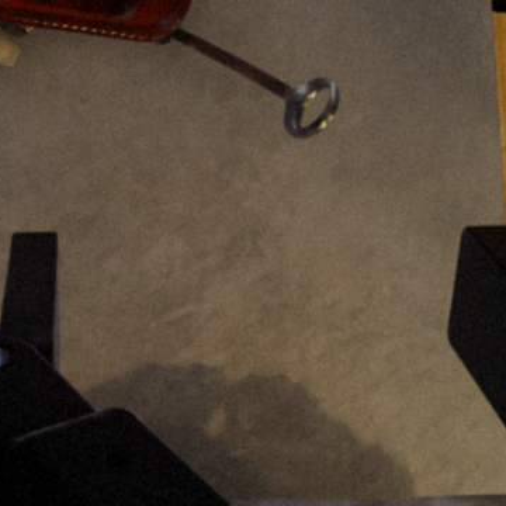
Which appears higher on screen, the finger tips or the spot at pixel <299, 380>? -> The finger tips.
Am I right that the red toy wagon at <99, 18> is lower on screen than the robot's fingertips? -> No.
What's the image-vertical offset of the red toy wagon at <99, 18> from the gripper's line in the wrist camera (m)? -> Up 0.031 m.
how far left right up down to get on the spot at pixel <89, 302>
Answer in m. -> Left 0.026 m, down 0.051 m.
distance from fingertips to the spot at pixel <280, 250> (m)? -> 0.125 m.
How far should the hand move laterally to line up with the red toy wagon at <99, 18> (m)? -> Left 0.024 m.
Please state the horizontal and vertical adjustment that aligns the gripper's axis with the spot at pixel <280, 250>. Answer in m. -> Right 0.029 m, down 0.048 m.
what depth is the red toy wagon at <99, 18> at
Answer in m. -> 0.207 m.
